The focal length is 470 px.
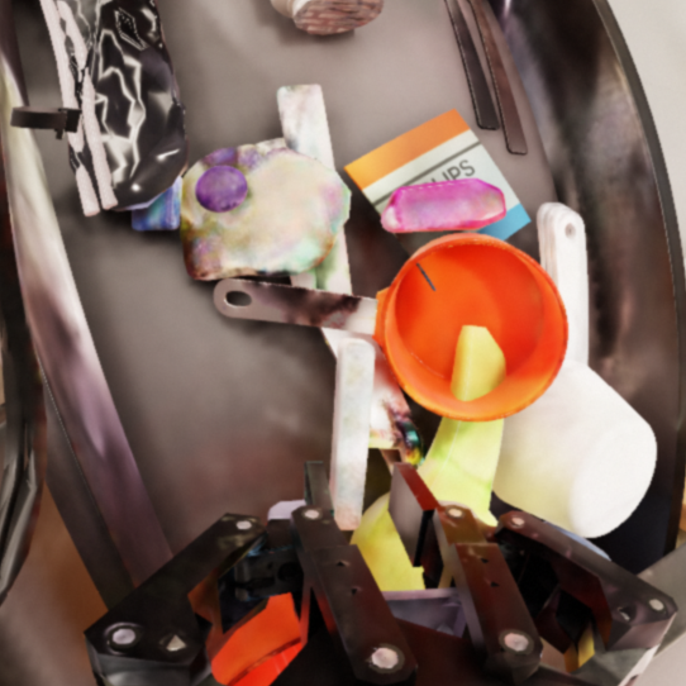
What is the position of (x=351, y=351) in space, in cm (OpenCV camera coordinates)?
(0.3, 0.3, 16.4)

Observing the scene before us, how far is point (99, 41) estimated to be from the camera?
0.158 metres

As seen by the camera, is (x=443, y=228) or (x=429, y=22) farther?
(x=429, y=22)

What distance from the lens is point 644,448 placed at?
18.8 centimetres

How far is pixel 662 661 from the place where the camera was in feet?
0.383

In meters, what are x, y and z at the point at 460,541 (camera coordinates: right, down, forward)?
(0.031, 0.048, 0.109)

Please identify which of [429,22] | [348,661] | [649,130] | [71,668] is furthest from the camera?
[429,22]

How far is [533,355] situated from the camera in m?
0.203

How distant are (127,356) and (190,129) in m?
0.106

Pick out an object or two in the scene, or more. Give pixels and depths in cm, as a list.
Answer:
- flat rounded slab (237, 218): 18.2 cm
- red measuring cup (530, 344): 20.6 cm

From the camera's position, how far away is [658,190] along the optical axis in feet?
0.592

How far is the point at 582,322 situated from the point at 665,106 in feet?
5.337

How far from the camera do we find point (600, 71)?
0.185 meters

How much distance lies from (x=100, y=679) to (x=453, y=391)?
177 millimetres

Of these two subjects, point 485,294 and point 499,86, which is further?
point 499,86

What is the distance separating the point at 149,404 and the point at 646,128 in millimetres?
263

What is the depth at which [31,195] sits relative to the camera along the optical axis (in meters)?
0.146

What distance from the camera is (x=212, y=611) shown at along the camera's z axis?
9.0cm
